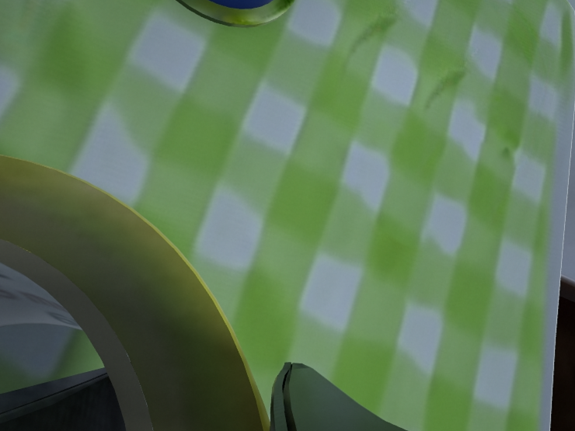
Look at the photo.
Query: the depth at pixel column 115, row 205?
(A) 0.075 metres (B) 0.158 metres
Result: A
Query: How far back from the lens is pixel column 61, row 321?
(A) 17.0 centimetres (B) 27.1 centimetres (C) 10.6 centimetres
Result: C
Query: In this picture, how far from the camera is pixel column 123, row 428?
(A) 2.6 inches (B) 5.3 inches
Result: A
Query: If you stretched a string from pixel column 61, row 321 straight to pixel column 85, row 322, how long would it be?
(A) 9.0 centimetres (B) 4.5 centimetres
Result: B
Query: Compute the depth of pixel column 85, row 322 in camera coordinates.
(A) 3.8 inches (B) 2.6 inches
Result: B
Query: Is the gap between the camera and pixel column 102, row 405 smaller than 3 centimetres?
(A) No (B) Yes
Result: A
